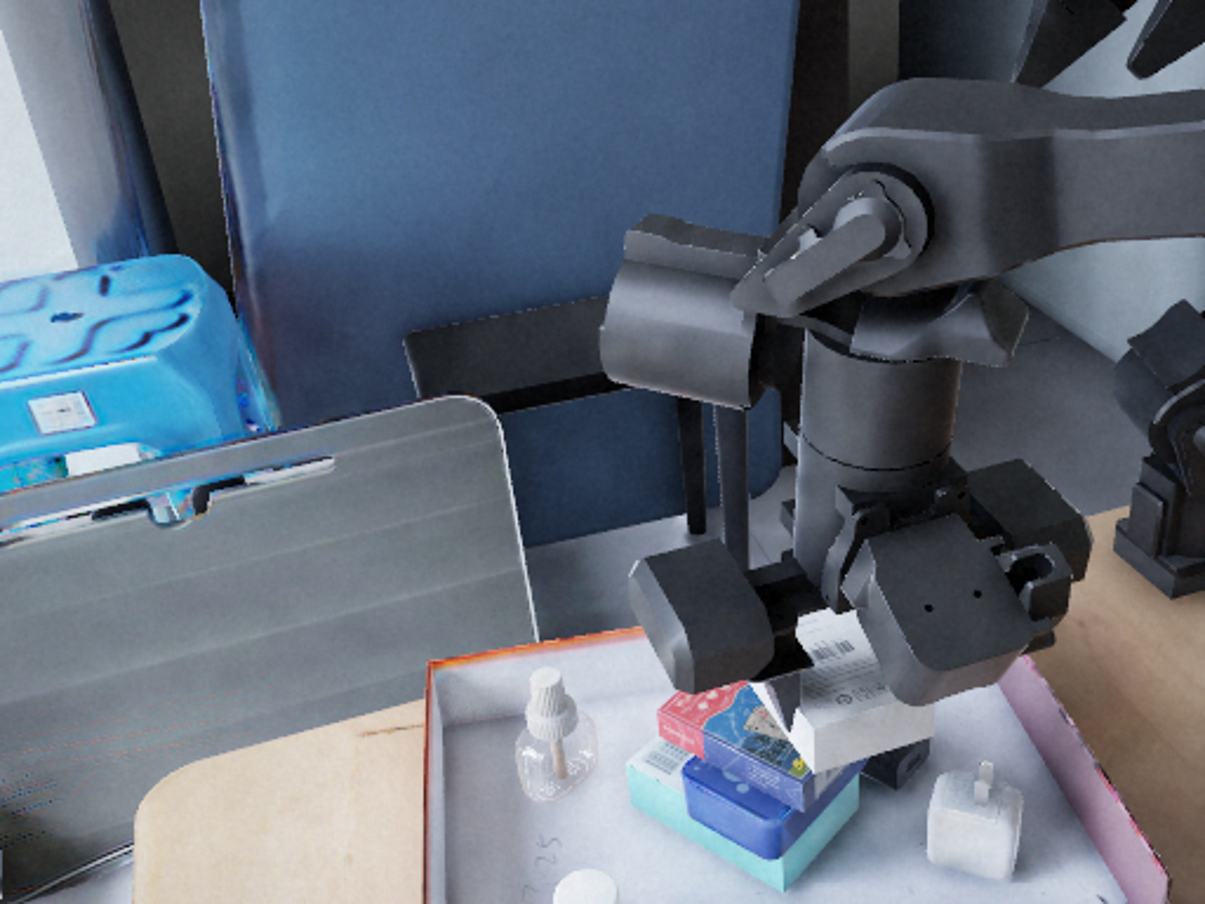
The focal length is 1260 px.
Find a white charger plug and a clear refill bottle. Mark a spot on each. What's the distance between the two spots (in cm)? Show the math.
White charger plug: pixel (984, 846), depth: about 61.0 cm
Clear refill bottle: pixel (568, 768), depth: about 68.2 cm
Gap across the image: about 20.4 cm
Depth gap = 68.2 - 61.0 = 7.2 cm
Total distance = sqrt(gap across the image^2 + depth gap^2) = sqrt(20.4^2 + 7.2^2) = 21.6 cm
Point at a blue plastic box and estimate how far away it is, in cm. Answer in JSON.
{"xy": [735, 813], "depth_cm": 60.4}
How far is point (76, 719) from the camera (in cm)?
113.7
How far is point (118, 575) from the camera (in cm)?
110.3
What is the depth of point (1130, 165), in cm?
37.4
